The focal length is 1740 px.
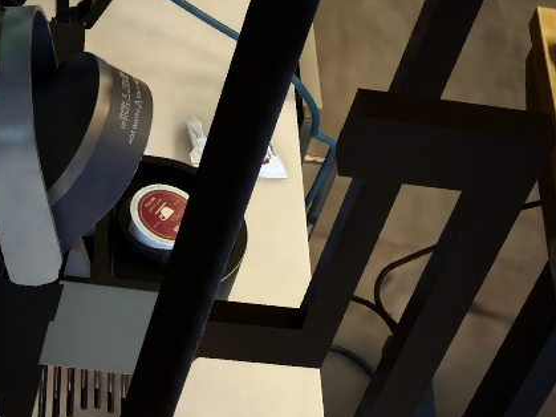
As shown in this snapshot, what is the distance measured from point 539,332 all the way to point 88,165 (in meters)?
1.016

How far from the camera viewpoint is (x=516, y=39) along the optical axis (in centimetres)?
320.6

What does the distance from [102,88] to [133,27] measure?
2.176 ft

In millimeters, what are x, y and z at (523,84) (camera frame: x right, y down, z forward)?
(442, -223, 3127)

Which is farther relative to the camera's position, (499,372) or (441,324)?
(499,372)

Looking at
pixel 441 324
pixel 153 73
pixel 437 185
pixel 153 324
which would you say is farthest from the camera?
pixel 153 73

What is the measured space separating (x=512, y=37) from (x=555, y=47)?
48.63 inches

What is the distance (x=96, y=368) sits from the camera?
1.164 m

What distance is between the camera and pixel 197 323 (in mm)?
560

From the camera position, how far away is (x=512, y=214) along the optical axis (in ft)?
1.512

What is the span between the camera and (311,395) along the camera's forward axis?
57.32 inches

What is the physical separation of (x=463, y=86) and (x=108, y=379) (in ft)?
5.948

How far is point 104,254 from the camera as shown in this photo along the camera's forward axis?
111.6 cm

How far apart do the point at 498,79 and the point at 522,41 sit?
126mm

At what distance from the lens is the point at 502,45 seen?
318.3 centimetres

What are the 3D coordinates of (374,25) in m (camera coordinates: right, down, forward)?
(0.175, -0.329, 3.132)

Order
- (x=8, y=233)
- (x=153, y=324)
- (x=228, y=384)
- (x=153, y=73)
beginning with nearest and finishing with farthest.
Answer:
(x=153, y=324) → (x=8, y=233) → (x=228, y=384) → (x=153, y=73)

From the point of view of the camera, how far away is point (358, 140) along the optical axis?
0.436 metres

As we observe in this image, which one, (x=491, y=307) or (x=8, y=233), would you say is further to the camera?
(x=491, y=307)

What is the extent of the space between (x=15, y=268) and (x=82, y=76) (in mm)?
127

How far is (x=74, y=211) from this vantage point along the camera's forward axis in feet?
3.465

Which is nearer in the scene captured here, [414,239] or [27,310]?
[27,310]

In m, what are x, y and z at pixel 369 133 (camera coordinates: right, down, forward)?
(0.023, -0.019, 0.434)
